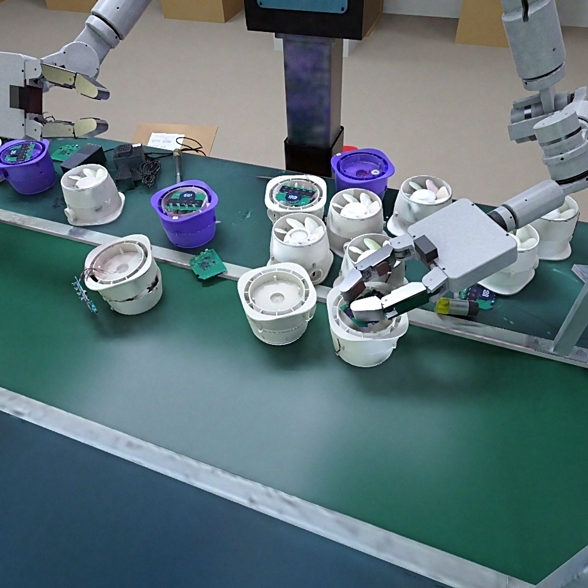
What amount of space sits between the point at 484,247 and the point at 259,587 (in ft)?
2.033

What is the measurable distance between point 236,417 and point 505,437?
45.3 cm

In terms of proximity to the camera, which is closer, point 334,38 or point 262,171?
point 334,38

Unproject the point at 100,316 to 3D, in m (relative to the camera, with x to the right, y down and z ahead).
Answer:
(-0.411, 0.048, 1.038)

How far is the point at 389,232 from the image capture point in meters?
1.176

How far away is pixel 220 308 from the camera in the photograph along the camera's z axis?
1043mm

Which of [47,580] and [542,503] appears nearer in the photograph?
[47,580]

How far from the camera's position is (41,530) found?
736 mm

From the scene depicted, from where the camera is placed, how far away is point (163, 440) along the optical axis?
2.749ft

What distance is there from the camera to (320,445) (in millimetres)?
823

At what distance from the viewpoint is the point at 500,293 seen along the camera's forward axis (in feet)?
3.331

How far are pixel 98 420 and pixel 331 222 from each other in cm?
62.4

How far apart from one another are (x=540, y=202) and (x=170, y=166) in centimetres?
98.6

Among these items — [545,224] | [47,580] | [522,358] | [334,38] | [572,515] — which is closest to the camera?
[47,580]

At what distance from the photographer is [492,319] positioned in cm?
98.4

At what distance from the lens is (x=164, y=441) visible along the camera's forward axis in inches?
32.95

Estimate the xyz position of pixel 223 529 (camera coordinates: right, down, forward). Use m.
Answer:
(-0.105, 0.350, 0.730)
